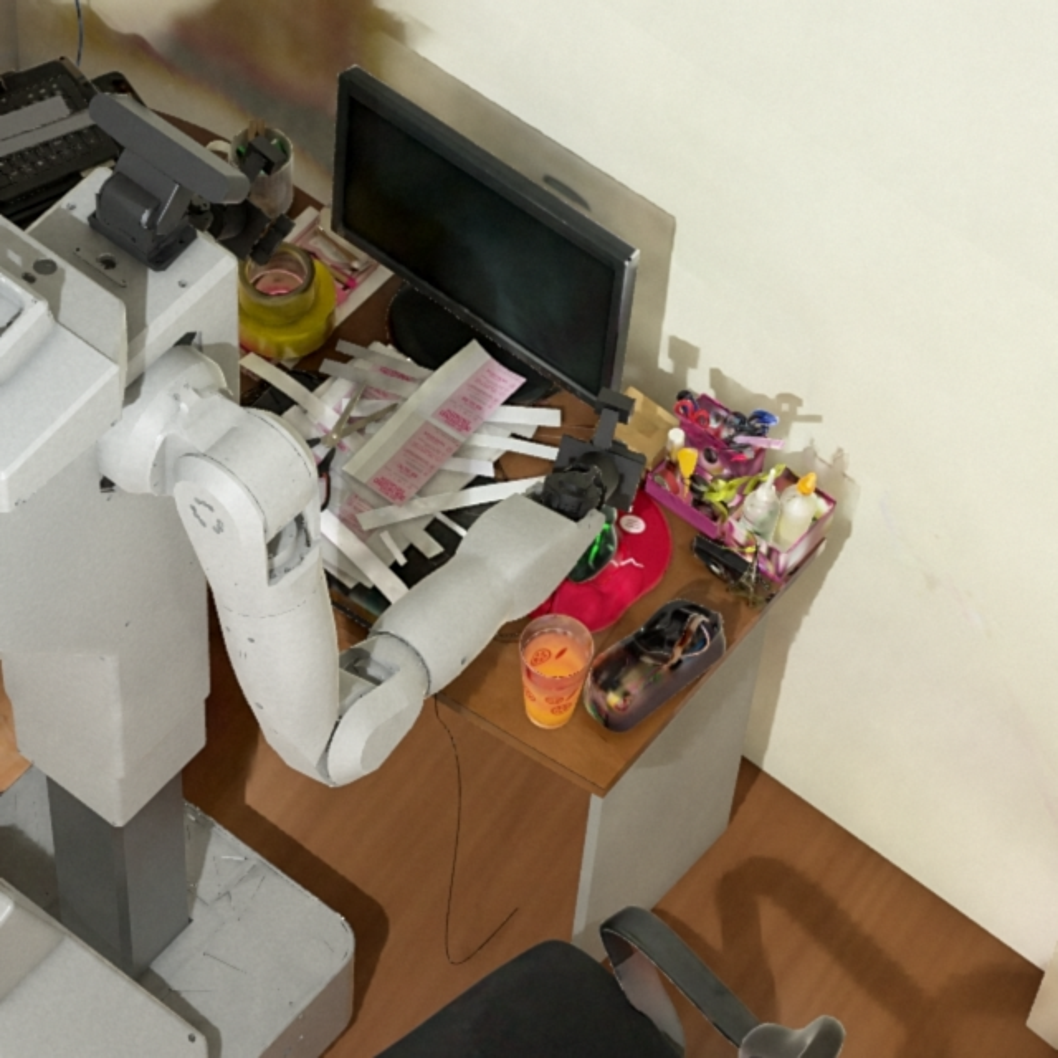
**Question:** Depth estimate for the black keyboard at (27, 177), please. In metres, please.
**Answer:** Around 4.64 meters

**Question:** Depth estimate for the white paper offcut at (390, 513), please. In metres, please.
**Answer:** Around 4.51 meters

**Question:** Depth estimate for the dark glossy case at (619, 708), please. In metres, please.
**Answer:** Around 4.34 meters

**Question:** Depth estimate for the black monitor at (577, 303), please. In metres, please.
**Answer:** Around 4.45 meters

